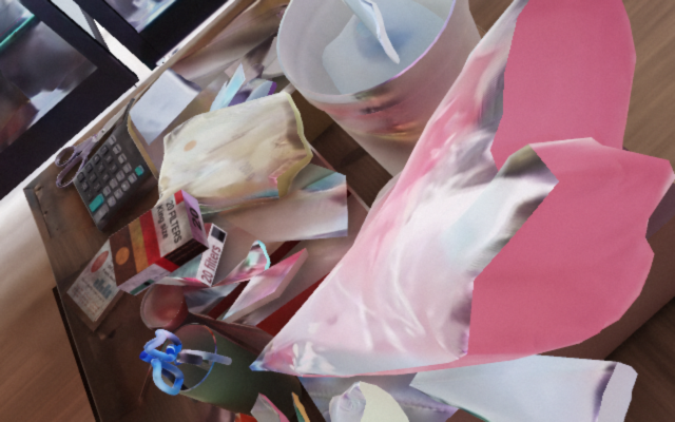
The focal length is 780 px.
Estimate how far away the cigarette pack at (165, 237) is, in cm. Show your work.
Physical size ~ 9.4 cm
Opposite edges: (114, 270), (201, 215)
Apparent size = sqrt((201 - 114)**2 + (270 - 215)**2) = 103 px
Distance from the camera = focal length * physical size / apparent size = 780 * 9.4 / 103 = 71.2 cm
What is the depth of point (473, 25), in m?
0.669
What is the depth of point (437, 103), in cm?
65.7
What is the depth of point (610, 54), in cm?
47.4
